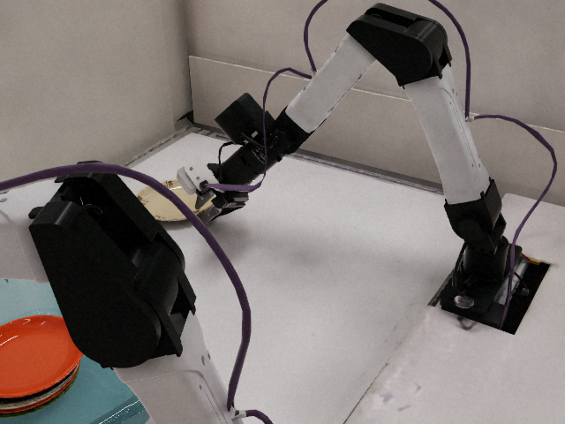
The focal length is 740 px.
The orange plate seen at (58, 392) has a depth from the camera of 3.0 ft.
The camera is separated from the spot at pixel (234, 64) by 5.3 ft.
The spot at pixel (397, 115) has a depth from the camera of 4.7 ft.
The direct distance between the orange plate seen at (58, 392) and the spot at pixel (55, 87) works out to 2.1 ft.
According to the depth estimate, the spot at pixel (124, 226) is 1.8 ft from the camera.
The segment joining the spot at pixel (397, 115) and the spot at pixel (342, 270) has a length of 1.3 ft.
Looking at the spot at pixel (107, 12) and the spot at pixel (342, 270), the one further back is the spot at pixel (107, 12).
